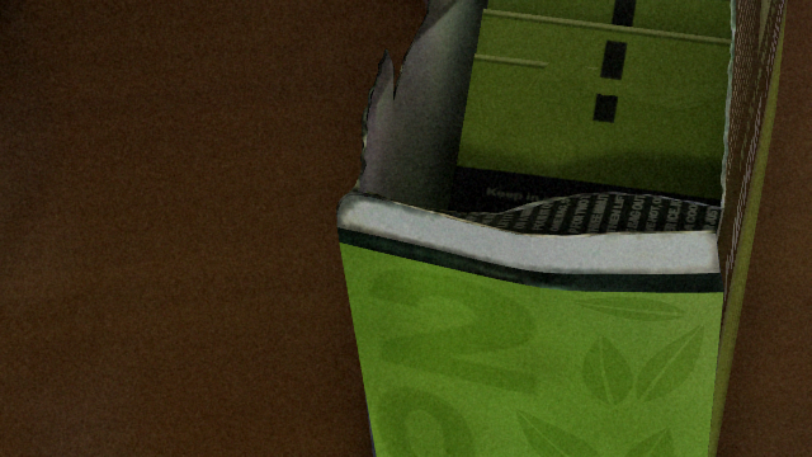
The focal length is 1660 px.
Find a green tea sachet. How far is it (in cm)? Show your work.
Position in the image: (679, 78)
Endpoints: (599, 93), (607, 24)
Size in pixels = √((607 − 599)² + (93 − 24)²) = 69 px
Real size ≈ 1.6 cm
Depth = focal length × real size ÷ size in pixels = 1660 × 1.6 ÷ 69 = 38.5 cm
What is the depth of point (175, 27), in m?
0.459
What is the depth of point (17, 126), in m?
0.437
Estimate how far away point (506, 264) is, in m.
0.281
